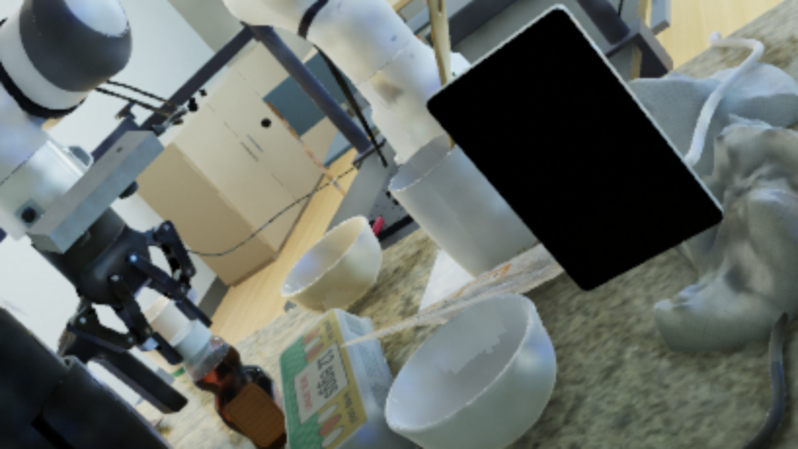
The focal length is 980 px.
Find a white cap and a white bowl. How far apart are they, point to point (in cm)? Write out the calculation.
White cap: at (188, 340), depth ≈ 91.2 cm
White bowl: at (438, 395), depth ≈ 73.5 cm
Gap in the image plane ≈ 21.3 cm
Depth gap = 91.2 − 73.5 = 17.7 cm
Total distance = √(gap in the image plane² + depth gap²) = √(21.3² + 17.7²) = 27.7 cm
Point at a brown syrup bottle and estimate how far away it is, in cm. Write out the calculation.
Position in the image: (215, 371)
Opposite edges: (220, 416), (266, 370)
Size in the image = √((266 − 220)² + (416 − 370)²) = 65 px
Physical size ≈ 6.1 cm
Depth = focal length × physical size / size in the image = 980 × 6.1 / 65 = 92.0 cm
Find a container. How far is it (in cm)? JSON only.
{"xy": [322, 379], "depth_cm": 82.3}
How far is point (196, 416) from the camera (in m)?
1.22
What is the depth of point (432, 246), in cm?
108.6
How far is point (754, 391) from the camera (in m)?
0.55
